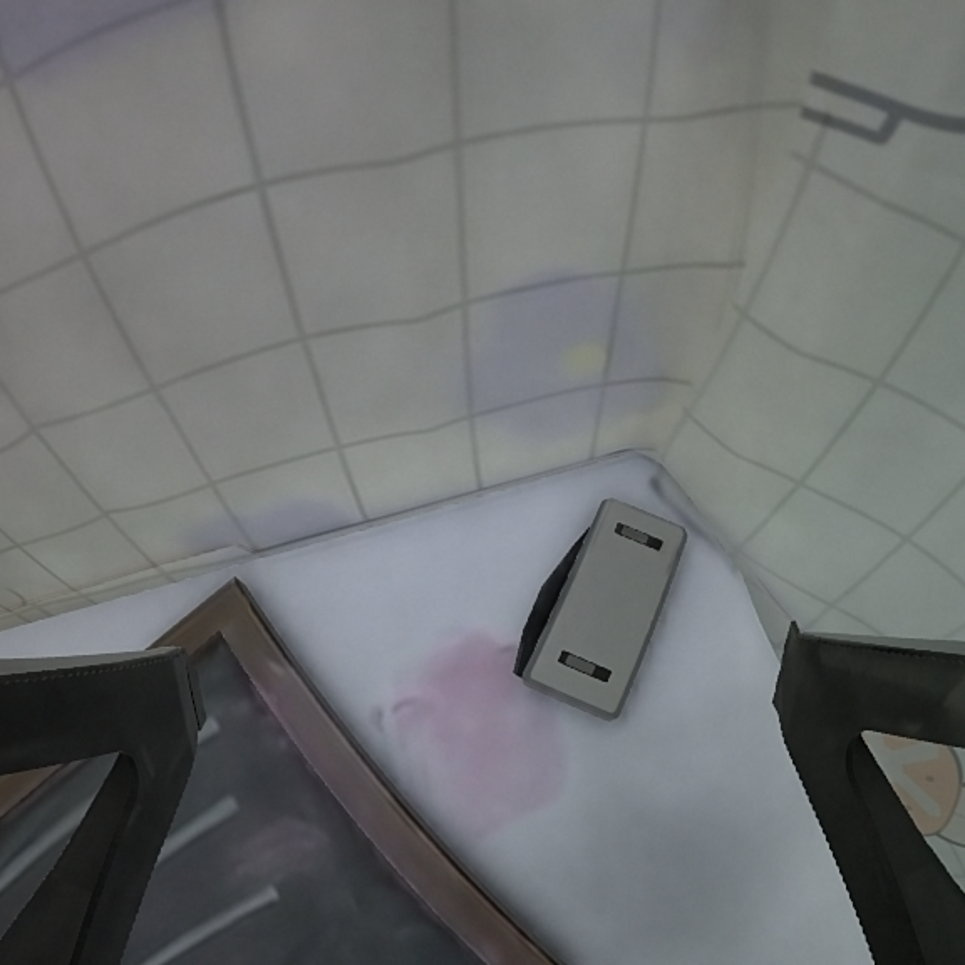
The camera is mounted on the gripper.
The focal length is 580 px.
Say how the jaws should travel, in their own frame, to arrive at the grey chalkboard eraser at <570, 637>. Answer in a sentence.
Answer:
The fingertips will meet the grey chalkboard eraser at <570, 637> after a gripper-frame move of 0.041 m right, 0.084 m down and 0.188 m forward.
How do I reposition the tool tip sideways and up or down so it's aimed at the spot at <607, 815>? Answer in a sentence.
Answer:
The alignment correction needed for the spot at <607, 815> in the tool frame is 0.060 m right and 0.168 m down.
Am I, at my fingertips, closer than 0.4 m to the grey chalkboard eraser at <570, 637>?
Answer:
yep
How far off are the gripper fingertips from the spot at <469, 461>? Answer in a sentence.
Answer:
The separation between the fingertips and the spot at <469, 461> measures 0.246 m.
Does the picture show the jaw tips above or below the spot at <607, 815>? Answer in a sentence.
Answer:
The jaw tips appear above the spot at <607, 815> in the picture.
